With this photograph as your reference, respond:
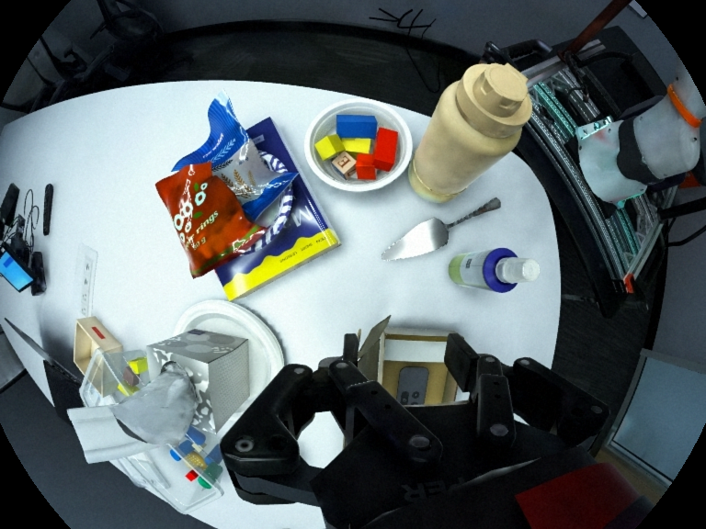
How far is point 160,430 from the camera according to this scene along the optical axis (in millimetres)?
213

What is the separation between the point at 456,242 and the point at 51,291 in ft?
3.653

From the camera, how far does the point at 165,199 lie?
0.282m

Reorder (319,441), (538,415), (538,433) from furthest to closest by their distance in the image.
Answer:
(319,441) → (538,415) → (538,433)

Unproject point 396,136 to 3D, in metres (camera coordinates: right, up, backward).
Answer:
(0.064, 0.188, -0.357)

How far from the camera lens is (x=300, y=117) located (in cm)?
41.7

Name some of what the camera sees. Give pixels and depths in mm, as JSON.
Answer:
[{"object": "chair", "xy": [144, 47], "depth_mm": 803}, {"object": "red chip bag", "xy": [200, 207], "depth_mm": 288}, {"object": "spray bottle", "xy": [492, 279], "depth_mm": 263}, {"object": "tan water bottle", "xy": [431, 167], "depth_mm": 301}, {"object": "blue snack bag", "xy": [241, 174], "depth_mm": 318}, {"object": "blue block", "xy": [342, 129], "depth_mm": 357}]

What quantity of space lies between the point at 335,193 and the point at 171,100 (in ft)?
1.546

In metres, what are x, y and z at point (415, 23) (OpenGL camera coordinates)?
(0.346, 1.325, -1.010)

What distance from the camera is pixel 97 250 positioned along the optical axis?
432 mm

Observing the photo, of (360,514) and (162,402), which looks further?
(162,402)

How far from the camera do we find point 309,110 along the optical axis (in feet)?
1.367

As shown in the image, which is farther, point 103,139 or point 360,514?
point 103,139

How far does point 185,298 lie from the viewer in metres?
0.419

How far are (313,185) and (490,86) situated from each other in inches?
12.31

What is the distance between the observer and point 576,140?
0.345m

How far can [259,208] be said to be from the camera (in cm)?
33.7

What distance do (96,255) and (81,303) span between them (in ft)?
0.502
